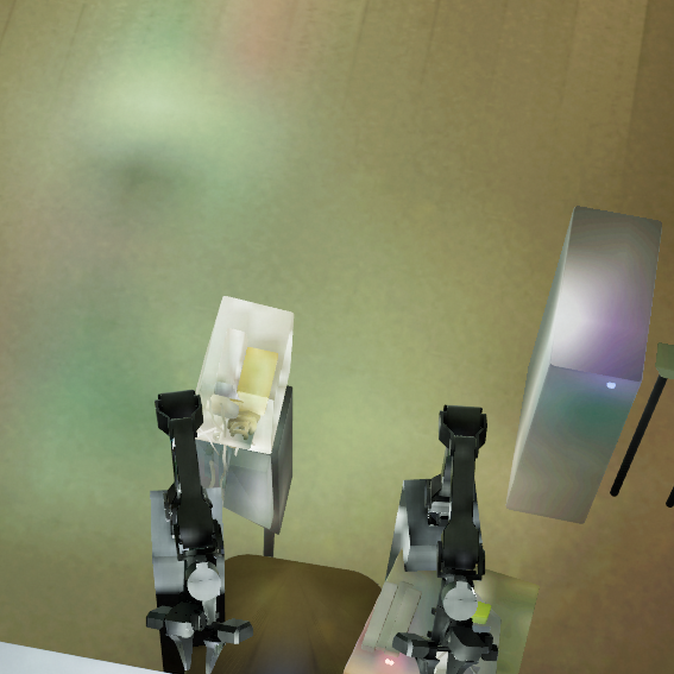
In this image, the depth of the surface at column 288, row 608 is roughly 13.8ft.
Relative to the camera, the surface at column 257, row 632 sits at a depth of 13.7ft.
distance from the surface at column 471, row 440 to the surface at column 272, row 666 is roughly 3.3ft
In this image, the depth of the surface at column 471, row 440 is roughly 11.1ft.
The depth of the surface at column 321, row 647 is 13.7ft.
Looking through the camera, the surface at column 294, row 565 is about 14.0ft away.
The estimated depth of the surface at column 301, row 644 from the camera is 13.7ft.
